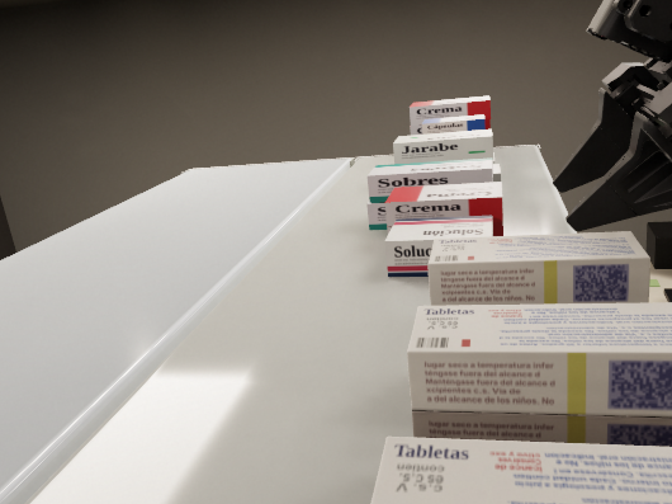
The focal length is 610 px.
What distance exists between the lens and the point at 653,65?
38.9 centimetres

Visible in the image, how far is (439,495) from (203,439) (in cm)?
20.0

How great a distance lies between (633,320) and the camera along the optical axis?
9.31 inches

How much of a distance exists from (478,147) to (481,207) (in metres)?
0.244

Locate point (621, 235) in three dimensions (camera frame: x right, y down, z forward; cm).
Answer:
(15.4, -0.9, 32.8)

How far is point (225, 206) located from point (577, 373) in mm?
678

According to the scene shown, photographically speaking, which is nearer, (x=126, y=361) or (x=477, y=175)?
(x=126, y=361)

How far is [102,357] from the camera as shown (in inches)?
17.35

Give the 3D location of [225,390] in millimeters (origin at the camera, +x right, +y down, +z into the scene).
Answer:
(-67, 84, 377)

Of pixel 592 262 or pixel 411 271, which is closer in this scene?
pixel 592 262

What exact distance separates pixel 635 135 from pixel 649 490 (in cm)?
23.5

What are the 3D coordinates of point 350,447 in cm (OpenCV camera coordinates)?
(0.8, 9.8, 30.9)

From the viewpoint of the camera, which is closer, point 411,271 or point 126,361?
point 126,361

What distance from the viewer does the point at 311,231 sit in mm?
681

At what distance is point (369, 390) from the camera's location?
0.358 meters

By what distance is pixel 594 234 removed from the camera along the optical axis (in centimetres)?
33.5

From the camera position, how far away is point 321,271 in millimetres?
558

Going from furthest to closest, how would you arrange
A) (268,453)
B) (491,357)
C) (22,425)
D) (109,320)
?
1. (109,320)
2. (22,425)
3. (268,453)
4. (491,357)

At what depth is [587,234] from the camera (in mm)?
336

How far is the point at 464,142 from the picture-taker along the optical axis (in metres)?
0.776

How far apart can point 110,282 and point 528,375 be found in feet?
1.535

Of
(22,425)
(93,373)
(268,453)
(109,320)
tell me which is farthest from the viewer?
(109,320)

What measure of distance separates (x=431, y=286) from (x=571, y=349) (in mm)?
110
